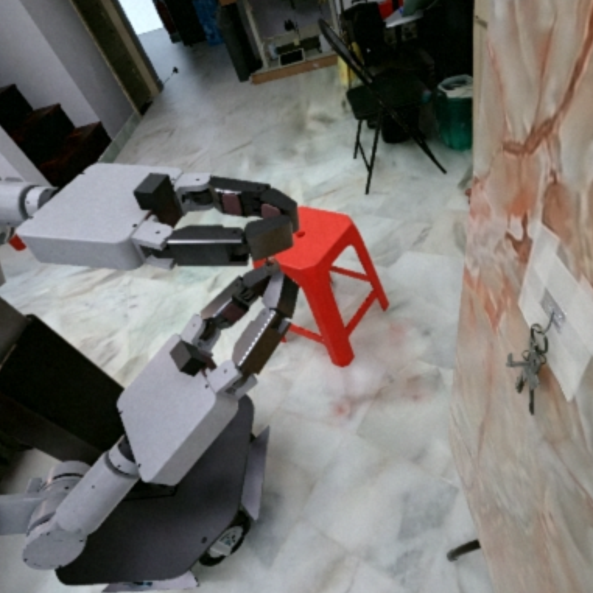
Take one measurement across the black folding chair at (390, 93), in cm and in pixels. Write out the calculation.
Physical size ~ 38.4 cm
Edge pixels: (350, 104), (424, 84)
Size in pixels = sqrt((424 - 350)**2 + (104 - 84)**2) = 77 px
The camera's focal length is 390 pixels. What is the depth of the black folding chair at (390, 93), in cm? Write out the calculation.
Distance from the camera = focal length * physical size / size in pixels = 390 * 38.4 / 77 = 194.5 cm
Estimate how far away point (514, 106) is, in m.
0.326
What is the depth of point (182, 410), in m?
0.462
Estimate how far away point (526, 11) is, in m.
0.282
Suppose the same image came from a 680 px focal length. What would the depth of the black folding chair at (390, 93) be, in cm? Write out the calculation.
Distance from the camera = focal length * physical size / size in pixels = 680 * 38.4 / 77 = 339.1 cm
